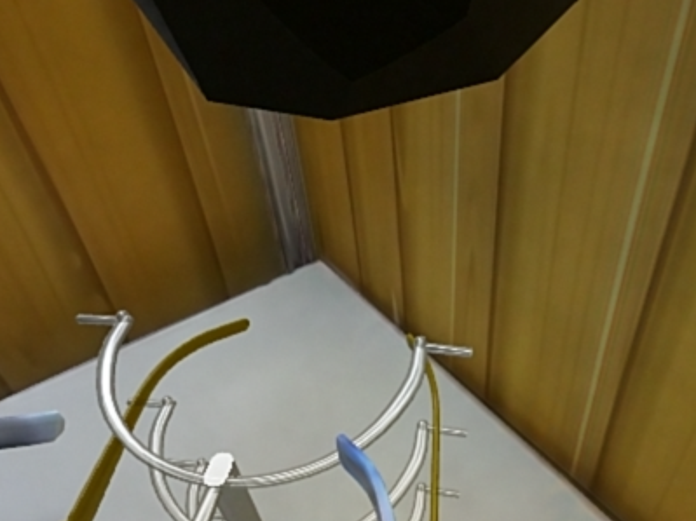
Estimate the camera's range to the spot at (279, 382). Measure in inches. 21.2
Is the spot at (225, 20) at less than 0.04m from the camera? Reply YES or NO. YES
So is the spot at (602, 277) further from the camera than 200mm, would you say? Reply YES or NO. YES
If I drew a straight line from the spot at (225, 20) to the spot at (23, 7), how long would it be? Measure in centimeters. 56.8
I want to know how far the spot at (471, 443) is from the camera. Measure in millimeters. 457
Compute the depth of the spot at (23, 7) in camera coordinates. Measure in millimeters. 504
